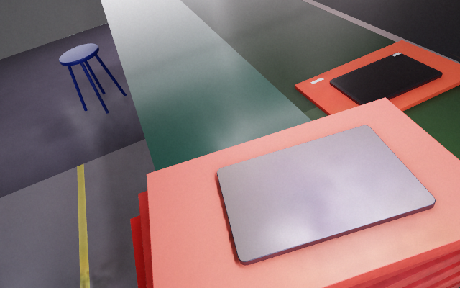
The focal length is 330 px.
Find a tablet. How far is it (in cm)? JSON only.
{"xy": [292, 205], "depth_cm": 43.4}
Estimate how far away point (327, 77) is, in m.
1.002
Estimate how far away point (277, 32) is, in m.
1.333
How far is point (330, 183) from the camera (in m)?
0.448
